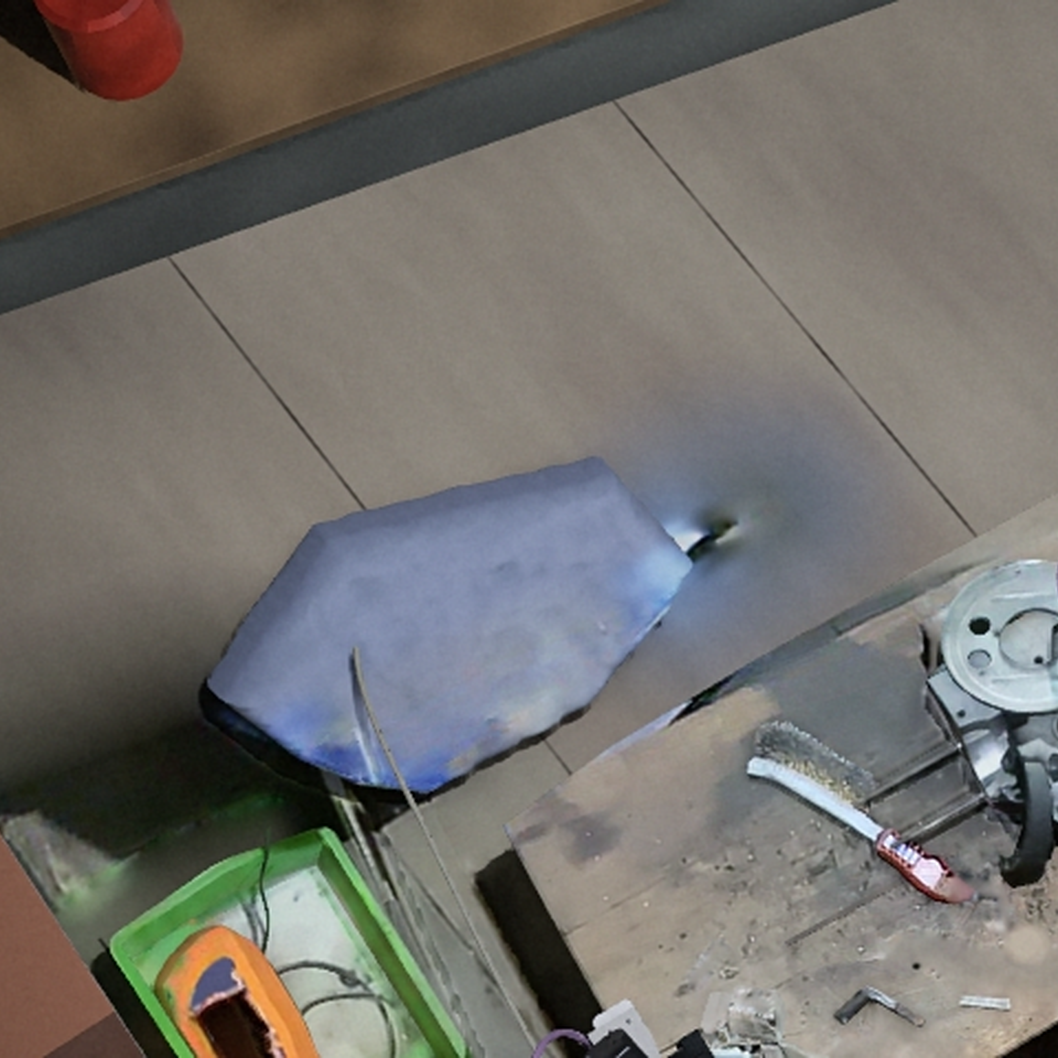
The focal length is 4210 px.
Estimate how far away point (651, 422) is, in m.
4.885
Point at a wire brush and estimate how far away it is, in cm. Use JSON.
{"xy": [783, 757], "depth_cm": 447.0}
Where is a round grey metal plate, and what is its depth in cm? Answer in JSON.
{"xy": [1019, 589], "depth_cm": 438.8}
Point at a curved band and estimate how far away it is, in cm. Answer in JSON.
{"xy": [1037, 836], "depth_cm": 434.3}
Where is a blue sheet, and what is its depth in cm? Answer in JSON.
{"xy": [571, 589], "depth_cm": 472.5}
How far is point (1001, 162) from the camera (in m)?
4.954
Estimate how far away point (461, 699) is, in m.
4.692
